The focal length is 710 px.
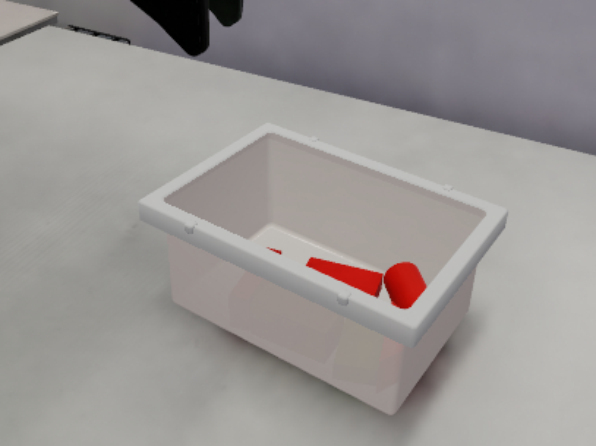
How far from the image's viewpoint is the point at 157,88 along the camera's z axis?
717 millimetres

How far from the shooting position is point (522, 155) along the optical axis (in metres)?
0.62

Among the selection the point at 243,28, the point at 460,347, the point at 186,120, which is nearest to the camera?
the point at 460,347

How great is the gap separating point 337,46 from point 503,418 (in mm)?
474

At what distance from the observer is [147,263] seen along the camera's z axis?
1.628 feet

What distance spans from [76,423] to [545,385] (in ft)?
0.85

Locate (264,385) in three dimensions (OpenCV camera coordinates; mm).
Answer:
(-18, 91, 411)

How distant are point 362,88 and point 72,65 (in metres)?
0.30

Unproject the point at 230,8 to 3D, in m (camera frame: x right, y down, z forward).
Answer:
(-0.040, -0.129, 0.426)

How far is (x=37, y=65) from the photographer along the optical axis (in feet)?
2.48

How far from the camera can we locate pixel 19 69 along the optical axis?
744 mm

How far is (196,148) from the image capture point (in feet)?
2.04

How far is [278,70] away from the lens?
31.73 inches

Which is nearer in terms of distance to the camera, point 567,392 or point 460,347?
point 567,392

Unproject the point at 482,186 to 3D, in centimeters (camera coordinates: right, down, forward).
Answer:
(15.4, -3.0, 58.2)

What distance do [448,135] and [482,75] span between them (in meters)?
0.09

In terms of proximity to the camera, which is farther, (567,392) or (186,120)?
(186,120)

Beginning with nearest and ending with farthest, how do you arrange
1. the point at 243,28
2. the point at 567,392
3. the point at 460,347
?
the point at 567,392, the point at 460,347, the point at 243,28

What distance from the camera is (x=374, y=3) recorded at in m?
0.71

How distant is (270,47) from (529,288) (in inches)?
17.34

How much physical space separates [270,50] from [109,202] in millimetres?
321

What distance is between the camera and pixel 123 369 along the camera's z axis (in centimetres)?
42.0
